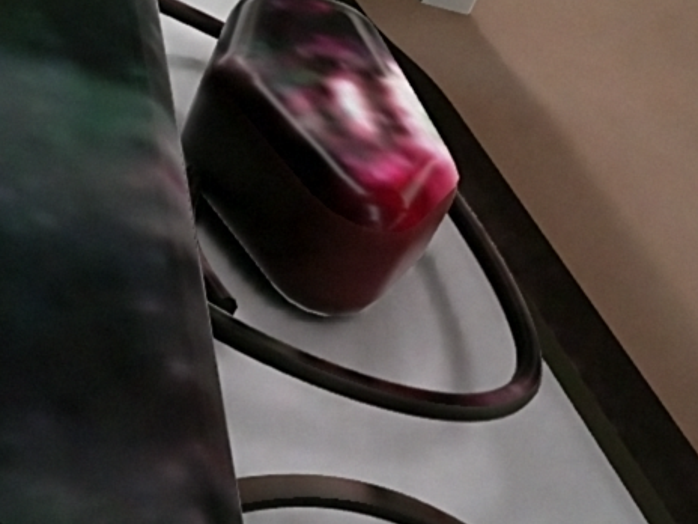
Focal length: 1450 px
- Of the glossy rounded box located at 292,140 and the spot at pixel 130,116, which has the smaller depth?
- The spot at pixel 130,116.
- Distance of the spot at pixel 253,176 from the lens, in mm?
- 253mm.
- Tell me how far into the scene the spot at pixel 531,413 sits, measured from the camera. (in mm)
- 260mm.
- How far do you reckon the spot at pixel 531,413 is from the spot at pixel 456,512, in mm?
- 34mm.
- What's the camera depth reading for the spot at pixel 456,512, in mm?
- 232mm.
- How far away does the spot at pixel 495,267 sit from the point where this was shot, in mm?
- 262mm.
